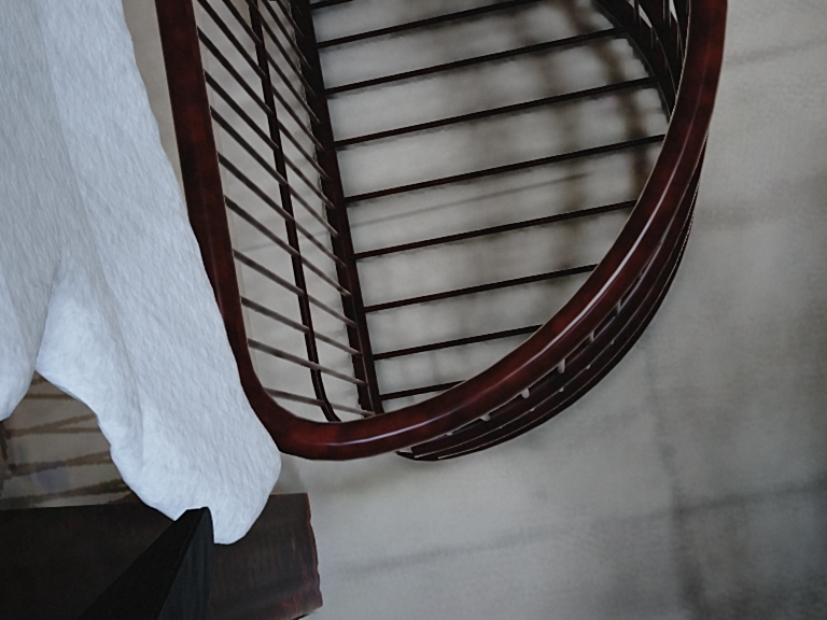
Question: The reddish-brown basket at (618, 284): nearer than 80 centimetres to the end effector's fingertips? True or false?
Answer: True

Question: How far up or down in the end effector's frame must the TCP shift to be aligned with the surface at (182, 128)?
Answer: 8.5 centimetres down

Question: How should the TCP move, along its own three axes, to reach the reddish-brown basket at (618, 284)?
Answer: 6.2 centimetres to the right; 13.4 centimetres down; 35.2 centimetres forward

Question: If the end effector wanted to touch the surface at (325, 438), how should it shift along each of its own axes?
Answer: 5.3 centimetres to the left; 18.7 centimetres down; 32.3 centimetres forward

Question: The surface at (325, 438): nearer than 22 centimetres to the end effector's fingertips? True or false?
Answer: False

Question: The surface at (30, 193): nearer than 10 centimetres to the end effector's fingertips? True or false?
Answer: False

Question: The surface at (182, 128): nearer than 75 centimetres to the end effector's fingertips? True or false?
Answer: True

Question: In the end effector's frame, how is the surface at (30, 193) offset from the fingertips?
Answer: 11.1 centimetres to the left; 4.0 centimetres down; 19.7 centimetres forward

